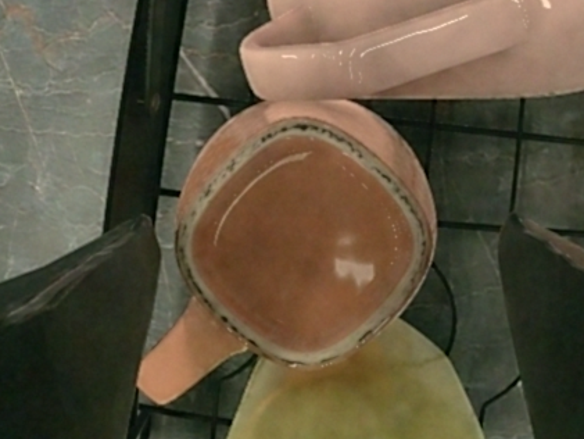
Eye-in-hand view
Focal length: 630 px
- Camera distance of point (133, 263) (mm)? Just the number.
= 125
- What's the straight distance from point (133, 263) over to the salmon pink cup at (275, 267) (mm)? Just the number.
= 32
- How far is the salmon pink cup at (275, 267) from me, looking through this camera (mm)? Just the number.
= 140
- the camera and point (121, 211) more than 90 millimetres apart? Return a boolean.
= True
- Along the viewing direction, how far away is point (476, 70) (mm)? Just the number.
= 170
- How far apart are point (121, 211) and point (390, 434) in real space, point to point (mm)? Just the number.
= 114
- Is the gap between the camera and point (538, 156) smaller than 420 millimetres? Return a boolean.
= True
